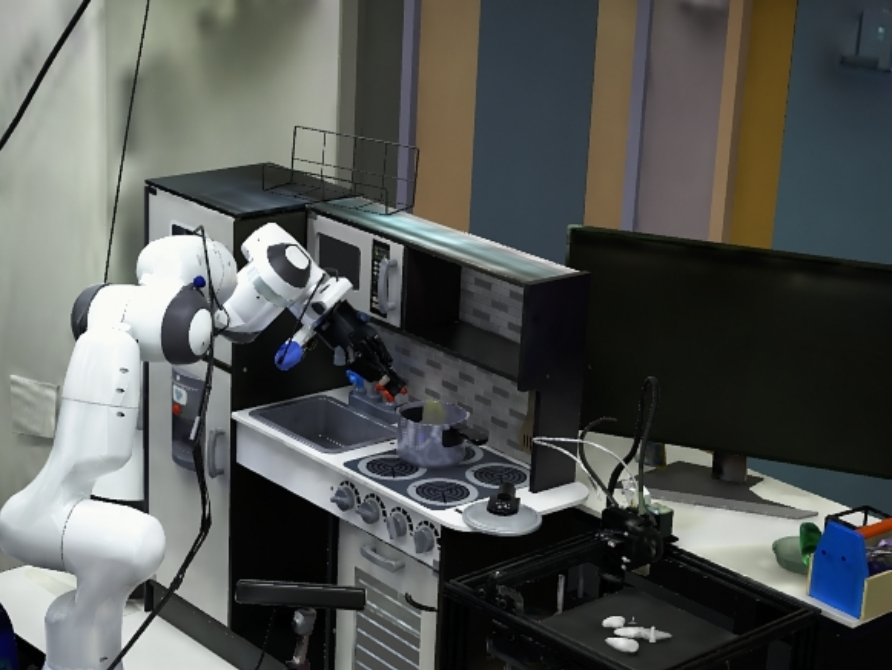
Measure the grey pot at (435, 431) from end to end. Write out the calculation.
Real span ≈ 15.7 cm
Opposite edges: (397, 434), (485, 434)
Apparent span = 485 − 397 = 88 px
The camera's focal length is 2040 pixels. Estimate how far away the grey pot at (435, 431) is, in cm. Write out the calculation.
Depth = focal length × real span ÷ apparent span = 2040 × 15.7 ÷ 88 = 364.0 cm
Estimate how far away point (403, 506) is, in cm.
338.2
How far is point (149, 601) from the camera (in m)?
4.100
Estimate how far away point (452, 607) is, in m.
3.147
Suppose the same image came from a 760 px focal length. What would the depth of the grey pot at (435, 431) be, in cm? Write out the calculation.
Depth = focal length × real span ÷ apparent span = 760 × 15.7 ÷ 88 = 135.6 cm
